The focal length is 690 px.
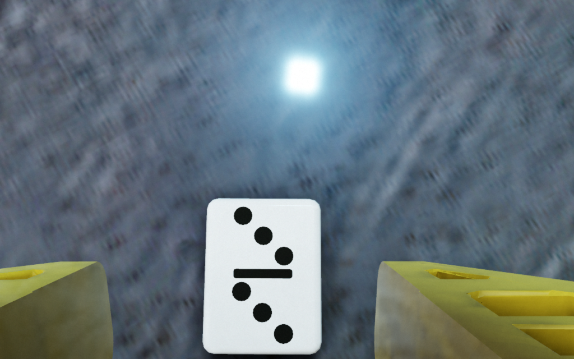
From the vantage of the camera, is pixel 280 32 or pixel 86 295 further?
pixel 280 32

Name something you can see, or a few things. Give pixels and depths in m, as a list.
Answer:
- tile (247, 276): 0.128 m

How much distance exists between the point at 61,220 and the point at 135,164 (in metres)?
0.019

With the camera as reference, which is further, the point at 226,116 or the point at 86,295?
the point at 226,116

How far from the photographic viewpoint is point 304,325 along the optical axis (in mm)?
126

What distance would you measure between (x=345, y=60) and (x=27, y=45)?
0.231ft

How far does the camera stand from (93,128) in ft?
0.487

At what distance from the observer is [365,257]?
14.2 cm

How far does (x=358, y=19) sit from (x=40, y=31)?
7.1 cm

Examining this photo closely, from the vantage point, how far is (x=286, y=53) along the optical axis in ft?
0.501

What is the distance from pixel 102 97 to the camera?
0.150 m

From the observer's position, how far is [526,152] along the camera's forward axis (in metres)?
0.148

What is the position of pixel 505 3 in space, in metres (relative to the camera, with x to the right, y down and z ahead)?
(0.050, -0.040, 0.156)

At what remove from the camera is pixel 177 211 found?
5.68 inches

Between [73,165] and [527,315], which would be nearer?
[527,315]

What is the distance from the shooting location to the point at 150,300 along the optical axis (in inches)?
5.51

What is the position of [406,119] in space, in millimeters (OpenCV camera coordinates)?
(26, -13, 149)

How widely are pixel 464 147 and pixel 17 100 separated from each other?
0.097m
